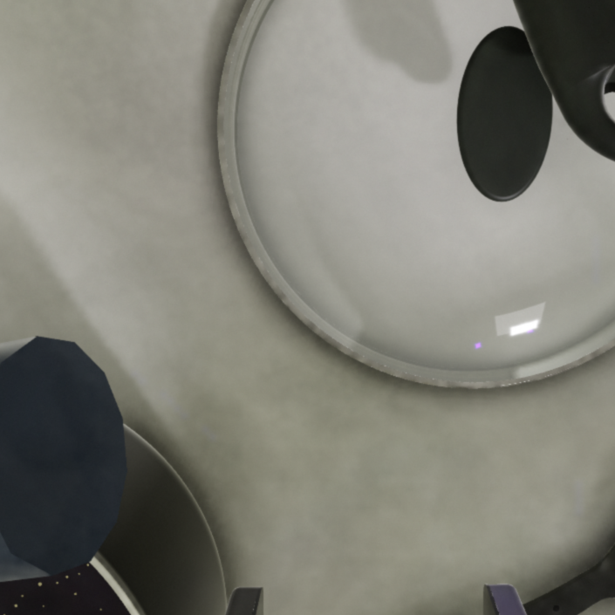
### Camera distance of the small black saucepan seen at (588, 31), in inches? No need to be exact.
8 in.

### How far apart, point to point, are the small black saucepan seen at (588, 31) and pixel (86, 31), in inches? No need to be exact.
roughly 9 in

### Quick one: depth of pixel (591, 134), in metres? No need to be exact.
I'd say 0.20 m.

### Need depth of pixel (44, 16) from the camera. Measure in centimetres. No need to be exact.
I'd say 31 cm.

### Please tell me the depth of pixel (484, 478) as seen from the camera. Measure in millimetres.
Depth: 326 mm.

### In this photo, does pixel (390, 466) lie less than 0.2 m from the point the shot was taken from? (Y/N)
N

